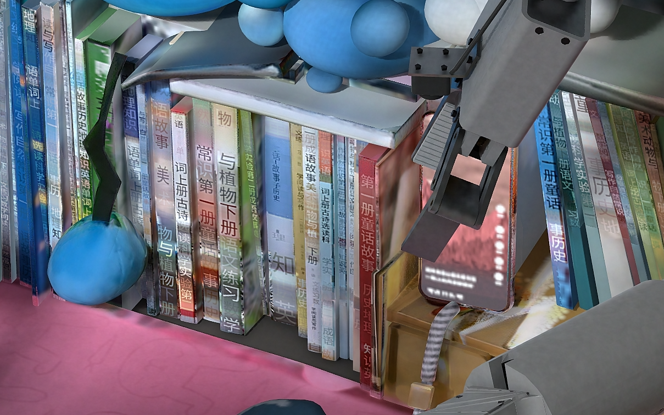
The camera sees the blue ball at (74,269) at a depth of 2.08 m.
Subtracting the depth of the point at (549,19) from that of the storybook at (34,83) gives 0.51 m.
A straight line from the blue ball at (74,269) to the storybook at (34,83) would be 0.15 m long.
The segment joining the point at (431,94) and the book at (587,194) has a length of 0.37 m.
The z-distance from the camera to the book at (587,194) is 1.96 m.
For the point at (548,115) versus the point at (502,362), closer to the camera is the point at (502,362).
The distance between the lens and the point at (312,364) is 2.12 m.
